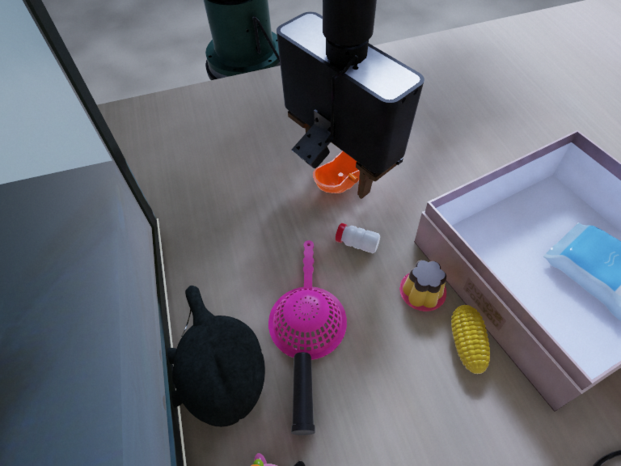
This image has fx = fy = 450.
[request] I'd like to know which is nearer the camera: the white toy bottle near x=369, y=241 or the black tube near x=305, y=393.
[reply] black tube
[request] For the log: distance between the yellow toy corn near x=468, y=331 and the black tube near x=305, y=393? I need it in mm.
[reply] 153
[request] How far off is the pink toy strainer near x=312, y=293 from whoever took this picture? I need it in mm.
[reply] 427
